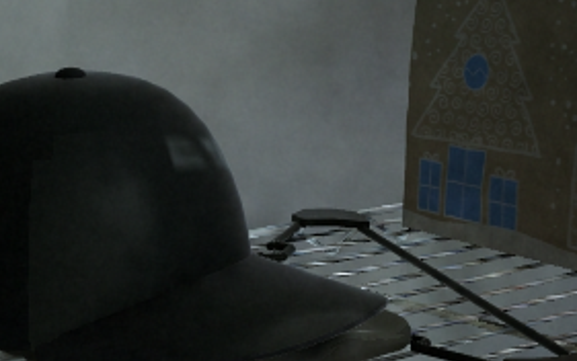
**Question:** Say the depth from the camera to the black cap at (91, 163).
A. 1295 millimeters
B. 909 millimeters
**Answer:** B.

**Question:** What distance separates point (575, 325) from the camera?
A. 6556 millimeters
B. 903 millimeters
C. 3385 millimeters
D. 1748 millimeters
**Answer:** D.

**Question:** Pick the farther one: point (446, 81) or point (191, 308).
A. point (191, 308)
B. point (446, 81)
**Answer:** B.

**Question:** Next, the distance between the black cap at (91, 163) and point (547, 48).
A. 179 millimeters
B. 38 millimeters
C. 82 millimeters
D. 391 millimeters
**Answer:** D.

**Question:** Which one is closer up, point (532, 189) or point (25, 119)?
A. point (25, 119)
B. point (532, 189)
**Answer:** A.

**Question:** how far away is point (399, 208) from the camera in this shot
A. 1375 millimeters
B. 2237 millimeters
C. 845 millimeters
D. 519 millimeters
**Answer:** A.

